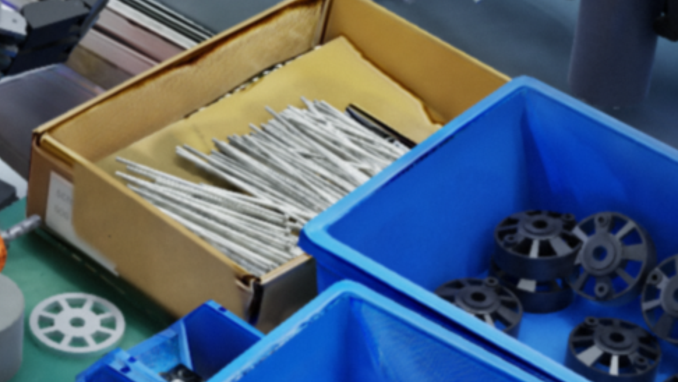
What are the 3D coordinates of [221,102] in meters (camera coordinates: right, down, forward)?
(-0.100, -0.075, 2.301)

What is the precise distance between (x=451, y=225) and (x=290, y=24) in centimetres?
30.4

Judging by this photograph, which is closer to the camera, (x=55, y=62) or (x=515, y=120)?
(x=55, y=62)

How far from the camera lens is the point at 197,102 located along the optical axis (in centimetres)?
232.5

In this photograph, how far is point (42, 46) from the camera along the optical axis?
77.22 inches

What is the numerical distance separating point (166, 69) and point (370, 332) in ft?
1.33

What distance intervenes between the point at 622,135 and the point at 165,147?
37.8 centimetres

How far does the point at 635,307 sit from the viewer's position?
7.279 ft

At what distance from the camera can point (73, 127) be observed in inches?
86.79

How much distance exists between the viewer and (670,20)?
7.668ft

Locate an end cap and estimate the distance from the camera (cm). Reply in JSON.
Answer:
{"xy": [615, 339], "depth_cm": 214.3}

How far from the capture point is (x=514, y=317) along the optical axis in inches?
84.78

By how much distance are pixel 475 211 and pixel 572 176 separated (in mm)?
86

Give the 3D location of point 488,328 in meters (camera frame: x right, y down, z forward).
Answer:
(0.107, 0.098, 1.943)

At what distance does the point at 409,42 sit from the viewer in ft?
7.72

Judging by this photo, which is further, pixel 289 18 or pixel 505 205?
pixel 289 18

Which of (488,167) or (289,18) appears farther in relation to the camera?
(289,18)

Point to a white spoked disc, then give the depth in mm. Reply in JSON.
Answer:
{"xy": [63, 328], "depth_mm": 2115}

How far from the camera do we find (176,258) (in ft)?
6.88
